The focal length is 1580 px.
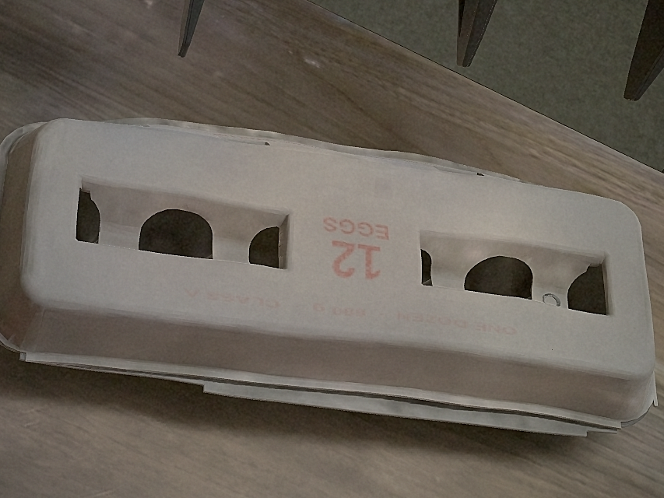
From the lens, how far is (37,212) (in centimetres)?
62.9

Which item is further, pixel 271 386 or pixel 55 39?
pixel 55 39

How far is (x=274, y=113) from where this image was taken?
30.39 inches

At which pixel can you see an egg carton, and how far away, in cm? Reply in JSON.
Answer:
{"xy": [229, 304], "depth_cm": 63.4}

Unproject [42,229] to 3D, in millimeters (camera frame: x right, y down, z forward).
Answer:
(-115, -8, 626)

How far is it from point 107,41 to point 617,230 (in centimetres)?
26.1

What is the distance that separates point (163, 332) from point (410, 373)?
107 mm

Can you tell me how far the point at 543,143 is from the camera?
808mm

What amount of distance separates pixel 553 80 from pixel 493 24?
0.346 ft

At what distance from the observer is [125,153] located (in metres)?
0.65

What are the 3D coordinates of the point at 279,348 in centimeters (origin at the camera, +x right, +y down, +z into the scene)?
(-2.2, 4.1, 64.5)

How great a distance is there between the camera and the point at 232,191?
0.66m

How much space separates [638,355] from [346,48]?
0.757ft

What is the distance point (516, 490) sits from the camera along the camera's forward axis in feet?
2.33

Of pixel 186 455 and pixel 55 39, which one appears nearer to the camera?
pixel 186 455

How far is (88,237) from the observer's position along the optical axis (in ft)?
2.31

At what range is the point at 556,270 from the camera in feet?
2.30

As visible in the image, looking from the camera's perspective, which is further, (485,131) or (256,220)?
(485,131)
